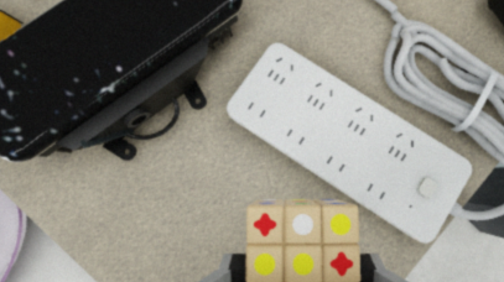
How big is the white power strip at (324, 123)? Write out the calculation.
Physical span: about 22.8 cm
Endpoints: (248, 73), (460, 212)
Span in pixels = sqrt((460 - 248)^2 + (212 - 73)^2) = 254 px
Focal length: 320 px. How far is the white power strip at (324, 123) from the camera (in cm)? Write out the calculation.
Distance from the camera = focal length * physical span / span in pixels = 320 * 22.8 / 254 = 28.7 cm
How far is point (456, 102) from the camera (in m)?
0.311
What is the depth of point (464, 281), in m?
0.988
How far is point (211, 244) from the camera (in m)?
0.298
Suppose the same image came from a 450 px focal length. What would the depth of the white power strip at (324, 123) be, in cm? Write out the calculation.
Distance from the camera = focal length * physical span / span in pixels = 450 * 22.8 / 254 = 40.4 cm
